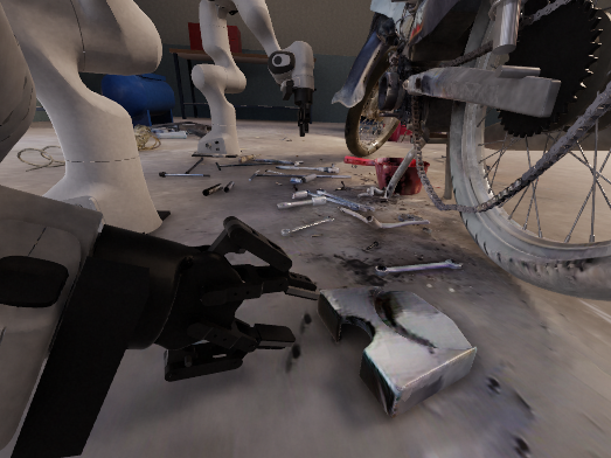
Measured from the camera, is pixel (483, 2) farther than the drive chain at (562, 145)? Yes.
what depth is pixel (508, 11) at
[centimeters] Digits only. 34.0
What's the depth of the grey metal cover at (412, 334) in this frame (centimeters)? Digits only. 29.7
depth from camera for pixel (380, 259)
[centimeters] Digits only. 50.6
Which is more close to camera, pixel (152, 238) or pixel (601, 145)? pixel (152, 238)
